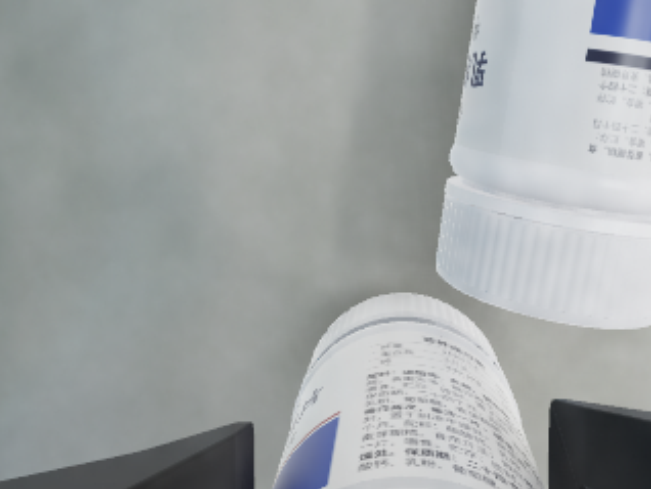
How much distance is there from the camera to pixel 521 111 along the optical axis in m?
0.115

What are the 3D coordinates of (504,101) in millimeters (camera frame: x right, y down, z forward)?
(31, -25, 117)

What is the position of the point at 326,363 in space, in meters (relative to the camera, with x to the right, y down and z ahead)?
(0.001, 0.021, 0.137)

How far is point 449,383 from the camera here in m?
0.115

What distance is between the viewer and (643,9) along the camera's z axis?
10.5 centimetres

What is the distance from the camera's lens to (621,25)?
0.106 m

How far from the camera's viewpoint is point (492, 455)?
0.319ft

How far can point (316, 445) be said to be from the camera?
104 millimetres

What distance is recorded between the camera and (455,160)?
130 mm

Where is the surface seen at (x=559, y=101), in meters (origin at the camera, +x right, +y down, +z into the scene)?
(0.039, -0.024, 0.111)

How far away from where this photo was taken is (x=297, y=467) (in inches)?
4.03

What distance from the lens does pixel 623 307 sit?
0.117 m
